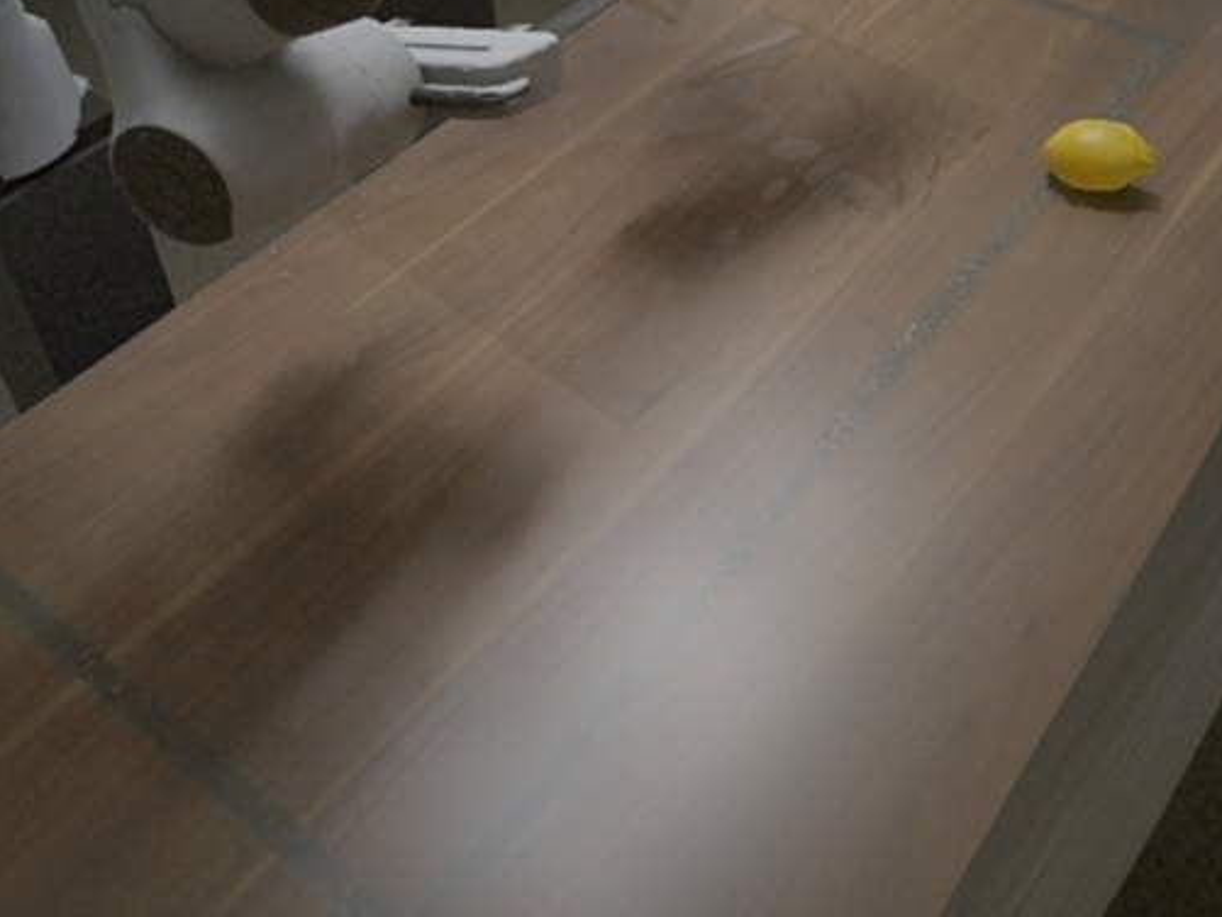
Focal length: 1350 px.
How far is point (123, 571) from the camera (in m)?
0.875
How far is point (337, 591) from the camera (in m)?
0.858
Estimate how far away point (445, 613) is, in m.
0.844
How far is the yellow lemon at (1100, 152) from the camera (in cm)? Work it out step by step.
Real size ≈ 5.5 cm
Edges: (1100, 120), (1100, 189)
Size in pixels = 189 - 120 = 69 px
Distance = focal length * real size / size in pixels = 1350 * 5.5 / 69 = 107.6 cm
